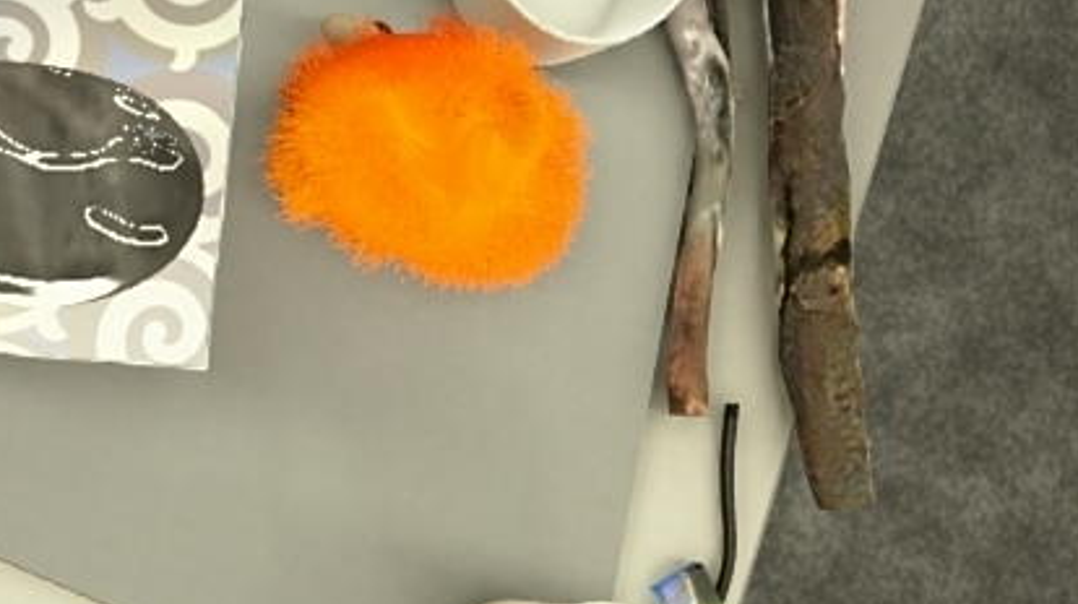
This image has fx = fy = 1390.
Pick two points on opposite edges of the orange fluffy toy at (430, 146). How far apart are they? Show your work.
True span ~ 11.5 cm
Opposite edges: (273, 109), (577, 181)
Apparent span = sqrt((577 - 273)**2 + (181 - 109)**2) = 312 px
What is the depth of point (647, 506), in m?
0.564
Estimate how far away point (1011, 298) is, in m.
1.457
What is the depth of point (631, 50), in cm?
56.6
